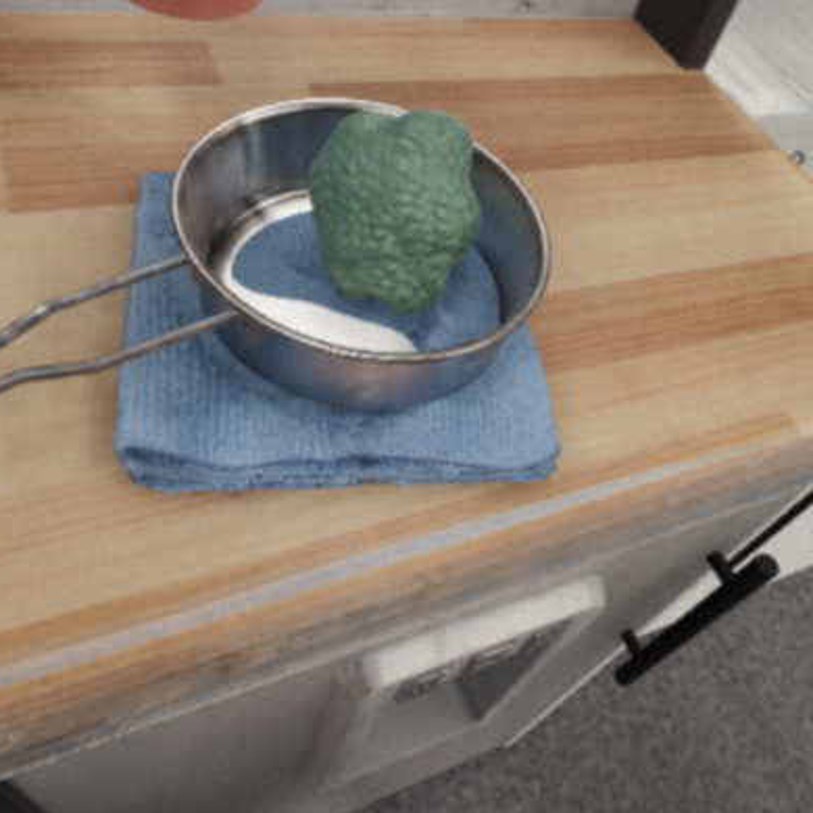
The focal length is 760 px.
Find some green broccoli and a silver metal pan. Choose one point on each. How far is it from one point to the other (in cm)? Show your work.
Green broccoli: at (388, 234), depth ≈ 18.0 cm
Silver metal pan: at (255, 328), depth ≈ 16.8 cm
Gap across the image ≈ 3.7 cm
Depth gap = 18.0 − 16.8 = 1.2 cm
Straight-line distance = √(gap across the image² + depth gap²) = √(3.7² + 1.2²) = 3.9 cm
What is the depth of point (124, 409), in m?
0.173
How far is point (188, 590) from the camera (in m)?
0.160
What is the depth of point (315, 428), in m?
0.183
